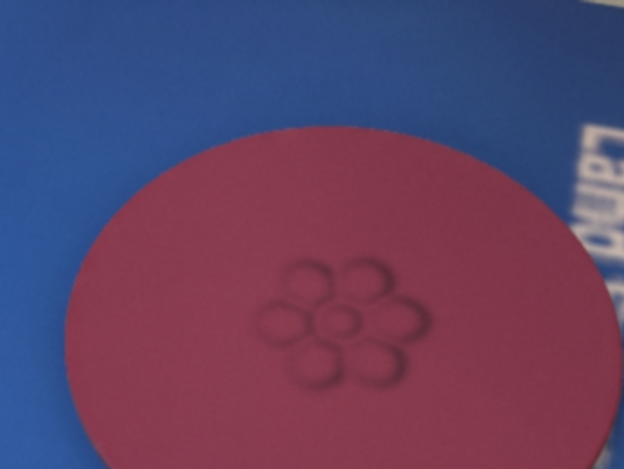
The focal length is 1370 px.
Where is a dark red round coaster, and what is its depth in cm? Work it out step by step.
Position in the image: (394, 296)
Endpoints: (65, 322), (618, 322)
Size in the image = 618 - 65 = 553 px
True size ≈ 8.9 cm
Distance = focal length · true size / size in the image = 1370 · 8.9 / 553 = 22.0 cm
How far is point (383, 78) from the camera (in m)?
0.26
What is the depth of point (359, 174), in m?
0.24
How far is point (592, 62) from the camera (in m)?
0.26
